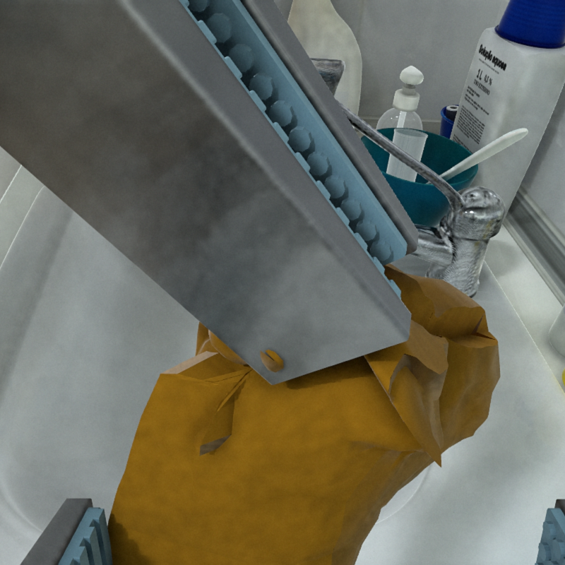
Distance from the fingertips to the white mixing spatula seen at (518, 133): 37.6 cm.
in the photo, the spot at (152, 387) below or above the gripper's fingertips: Above.
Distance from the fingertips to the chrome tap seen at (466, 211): 35.7 cm.
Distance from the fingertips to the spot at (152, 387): 43.1 cm.
